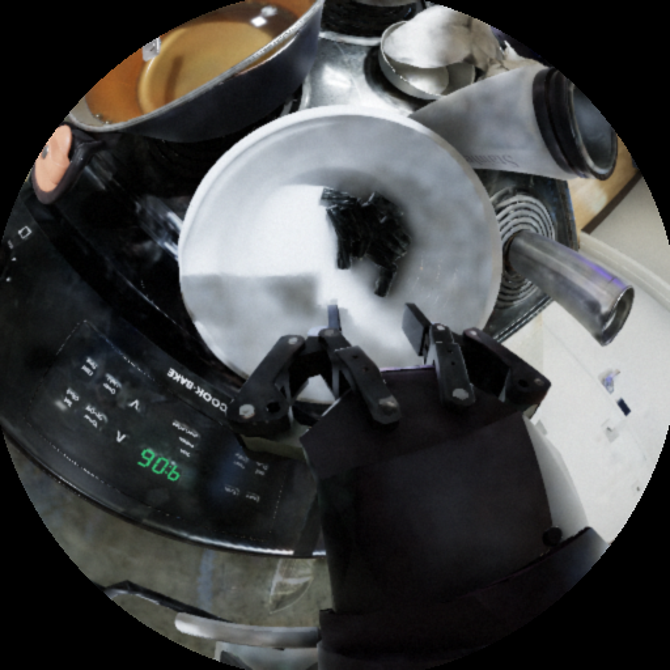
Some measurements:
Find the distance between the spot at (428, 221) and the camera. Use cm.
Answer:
22.3 cm
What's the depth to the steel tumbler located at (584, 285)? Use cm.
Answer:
15.3 cm
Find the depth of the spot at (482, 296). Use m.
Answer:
0.195 m
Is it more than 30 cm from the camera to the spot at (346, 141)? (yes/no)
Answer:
no
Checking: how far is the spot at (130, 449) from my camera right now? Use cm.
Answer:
11.4 cm
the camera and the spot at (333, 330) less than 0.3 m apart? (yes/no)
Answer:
yes
